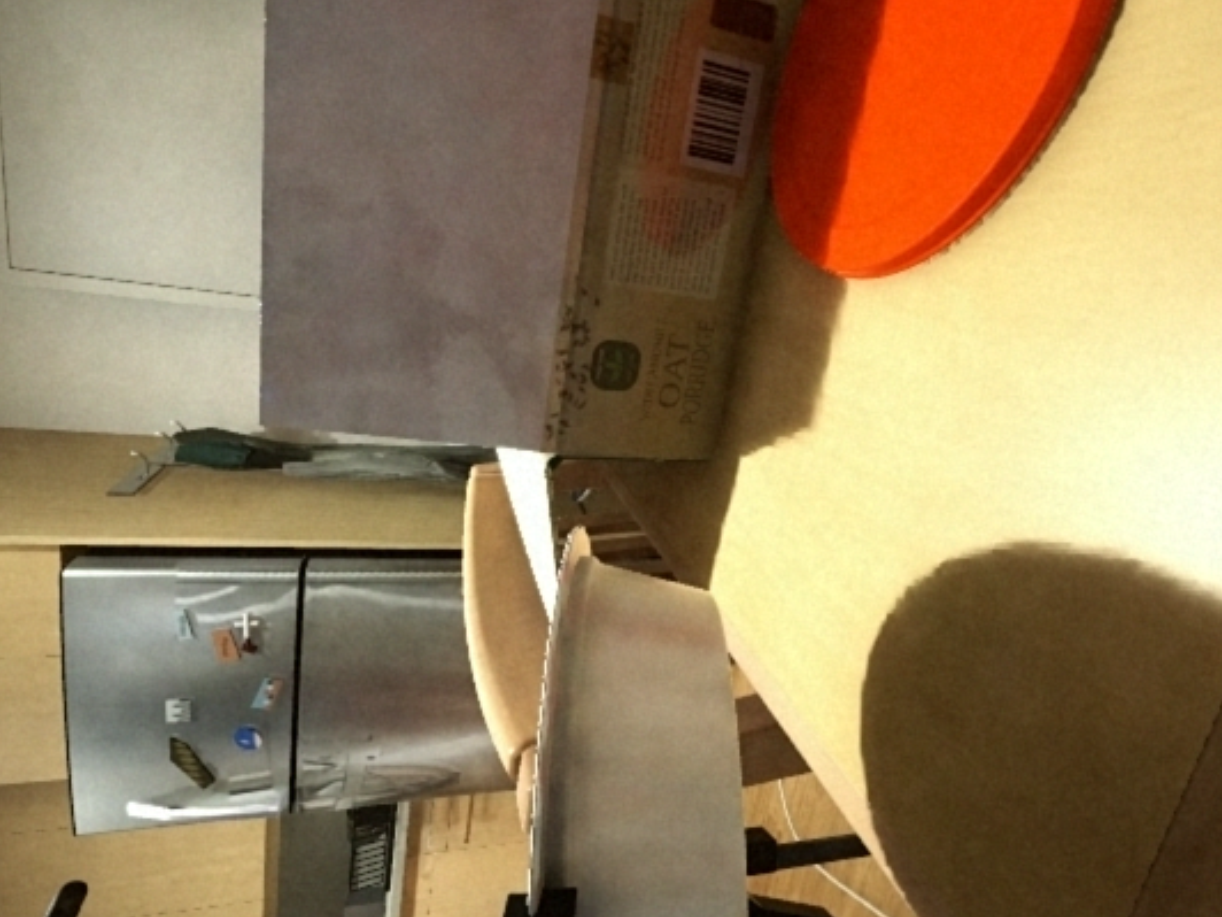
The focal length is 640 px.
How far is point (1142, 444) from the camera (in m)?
0.151
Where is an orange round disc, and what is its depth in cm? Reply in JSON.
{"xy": [915, 90], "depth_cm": 21.9}
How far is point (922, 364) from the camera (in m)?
0.219
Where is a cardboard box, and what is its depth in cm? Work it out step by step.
Pixel: (485, 56)
Edges: (262, 179), (764, 188)
Apparent size = √((764 − 262)² + (188 − 179)²) = 502 px
Actual size ≈ 23.1 cm
Depth = focal length × actual size / apparent size = 640 × 23.1 / 502 = 29.5 cm
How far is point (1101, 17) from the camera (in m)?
0.165
